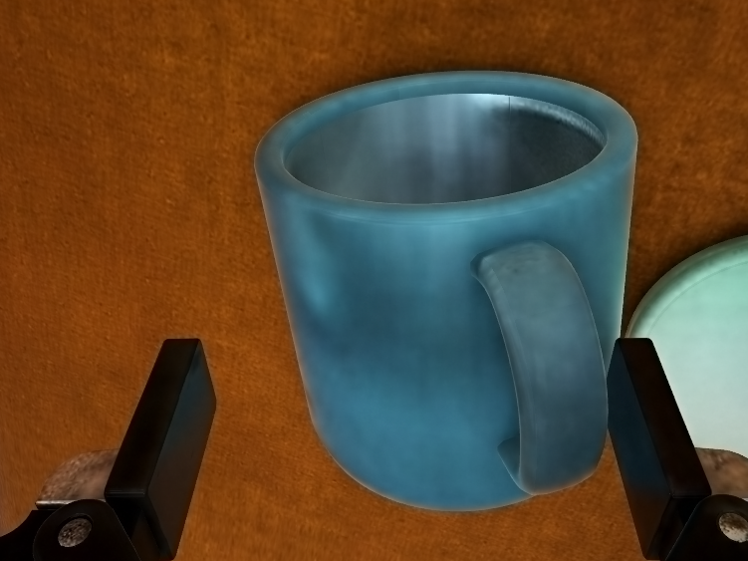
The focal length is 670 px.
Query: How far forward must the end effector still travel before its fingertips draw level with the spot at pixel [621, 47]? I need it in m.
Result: Approximately 0.057 m
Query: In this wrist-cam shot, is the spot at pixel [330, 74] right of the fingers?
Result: Nope
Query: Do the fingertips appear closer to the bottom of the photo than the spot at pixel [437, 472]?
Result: Nope
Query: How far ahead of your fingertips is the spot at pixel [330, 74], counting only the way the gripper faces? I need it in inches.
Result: Approximately 2.7 in
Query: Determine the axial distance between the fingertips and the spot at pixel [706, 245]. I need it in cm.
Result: Approximately 4.4 cm
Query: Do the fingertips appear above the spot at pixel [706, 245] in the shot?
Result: Nope
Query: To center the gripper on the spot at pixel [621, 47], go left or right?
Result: Right
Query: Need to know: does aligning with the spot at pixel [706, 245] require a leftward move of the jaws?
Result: Nope
